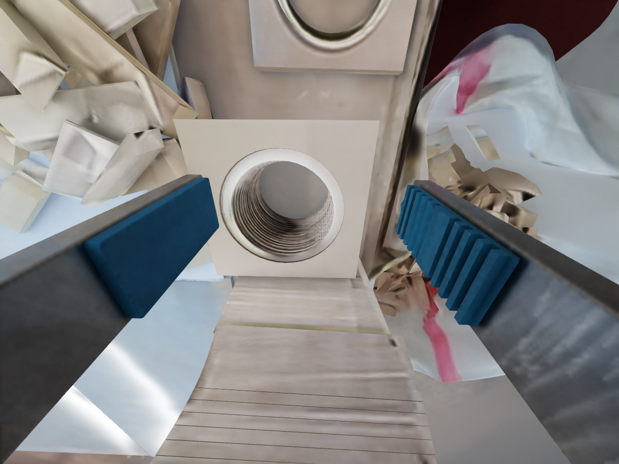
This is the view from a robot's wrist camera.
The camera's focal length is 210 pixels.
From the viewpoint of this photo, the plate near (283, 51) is 17 centimetres away.
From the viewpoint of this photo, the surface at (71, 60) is 13 centimetres away.
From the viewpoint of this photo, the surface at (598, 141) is 20 centimetres away.
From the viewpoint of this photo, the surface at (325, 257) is 17 centimetres away.
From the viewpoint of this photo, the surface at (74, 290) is 4 centimetres away.
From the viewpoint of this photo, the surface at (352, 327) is 15 centimetres away.
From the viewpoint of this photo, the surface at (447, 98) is 21 centimetres away.
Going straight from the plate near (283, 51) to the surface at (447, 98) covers 16 centimetres.
